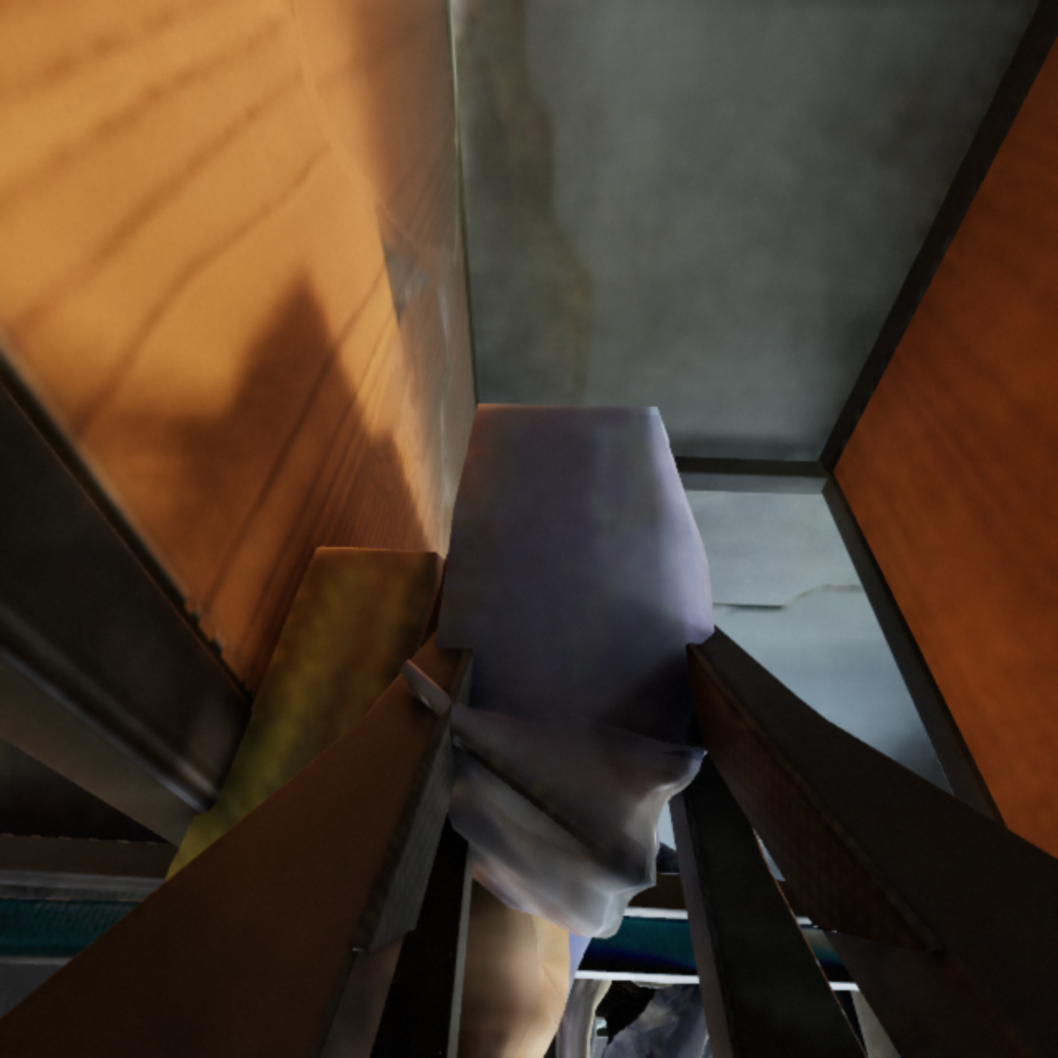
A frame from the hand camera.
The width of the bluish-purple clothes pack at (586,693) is 2.8 cm.
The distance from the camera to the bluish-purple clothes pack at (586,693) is 7.2 cm.
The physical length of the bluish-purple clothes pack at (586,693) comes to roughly 7.7 cm.
